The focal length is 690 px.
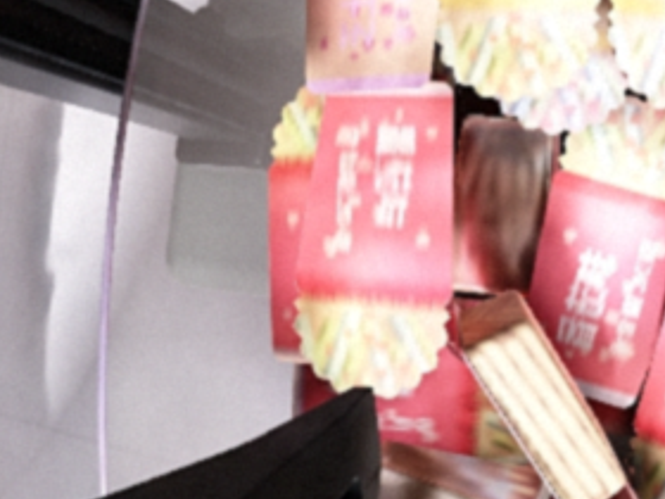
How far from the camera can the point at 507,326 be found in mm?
197

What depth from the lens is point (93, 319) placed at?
124.5cm

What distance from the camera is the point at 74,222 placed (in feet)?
4.161

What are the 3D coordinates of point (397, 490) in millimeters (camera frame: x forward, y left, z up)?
(258, -23, -93)

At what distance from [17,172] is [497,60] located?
1316mm

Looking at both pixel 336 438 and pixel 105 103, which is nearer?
pixel 336 438

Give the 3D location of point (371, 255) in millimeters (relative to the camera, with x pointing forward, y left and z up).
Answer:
(242, -14, -2)

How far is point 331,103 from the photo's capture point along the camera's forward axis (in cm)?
25.0

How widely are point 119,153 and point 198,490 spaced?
153 mm

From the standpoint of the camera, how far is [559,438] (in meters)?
0.197

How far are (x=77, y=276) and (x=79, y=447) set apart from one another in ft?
1.057

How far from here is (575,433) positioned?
0.197m

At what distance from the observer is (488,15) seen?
0.230 meters

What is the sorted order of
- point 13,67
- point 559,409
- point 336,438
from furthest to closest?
point 13,67 > point 559,409 > point 336,438

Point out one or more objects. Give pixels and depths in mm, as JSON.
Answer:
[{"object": "yellow snack container", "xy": [366, 24], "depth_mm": 247}, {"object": "red snack package", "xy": [388, 198], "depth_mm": 241}, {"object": "stick snack tray", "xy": [545, 419], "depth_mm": 197}]

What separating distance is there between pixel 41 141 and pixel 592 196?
1.288 metres

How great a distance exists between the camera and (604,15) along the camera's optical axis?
0.772 ft

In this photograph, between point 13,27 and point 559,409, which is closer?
point 559,409
